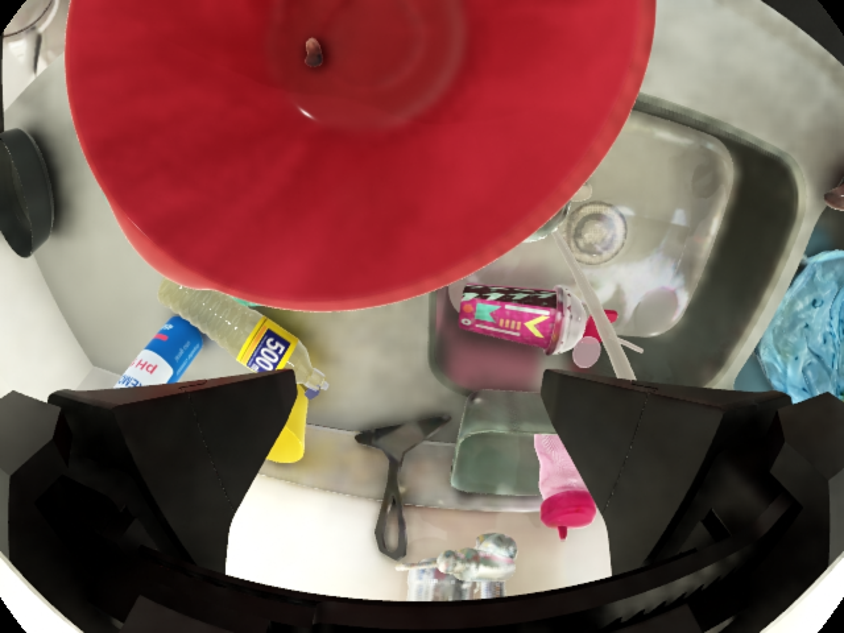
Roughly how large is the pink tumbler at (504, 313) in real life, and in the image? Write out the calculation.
Actual size: about 11.6 cm
Opposite edges: (460, 307), (554, 320)
Apparent size = sqrt((554 - 460)^2 + (320 - 307)^2) = 95 px
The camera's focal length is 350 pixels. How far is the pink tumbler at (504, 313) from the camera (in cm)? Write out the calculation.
Depth = focal length * actual size / apparent size = 350 * 11.6 / 95 = 42.7 cm
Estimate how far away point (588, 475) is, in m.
0.08
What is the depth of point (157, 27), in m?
0.11
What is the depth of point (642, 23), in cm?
6.5
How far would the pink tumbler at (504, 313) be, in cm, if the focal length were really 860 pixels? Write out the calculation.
Depth = focal length * actual size / apparent size = 860 * 11.6 / 95 = 105.0 cm
